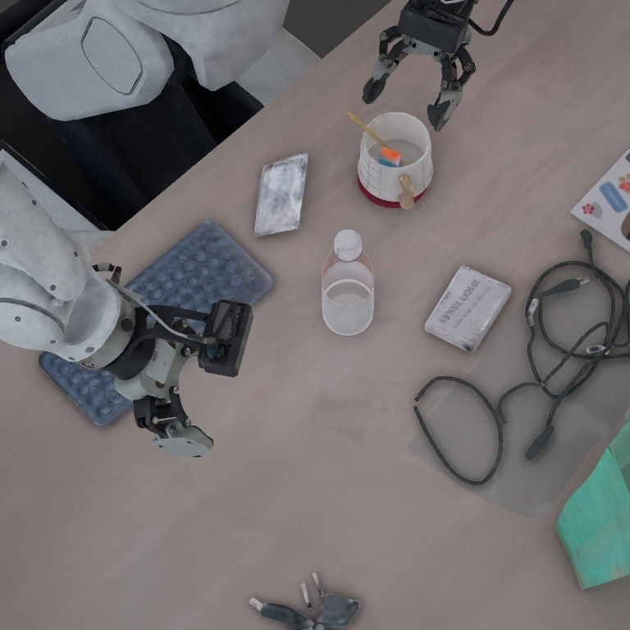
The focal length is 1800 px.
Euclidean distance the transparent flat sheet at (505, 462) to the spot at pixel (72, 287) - 2 feet
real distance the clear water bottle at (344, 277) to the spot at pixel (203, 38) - 1 foot
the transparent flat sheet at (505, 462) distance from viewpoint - 6 feet
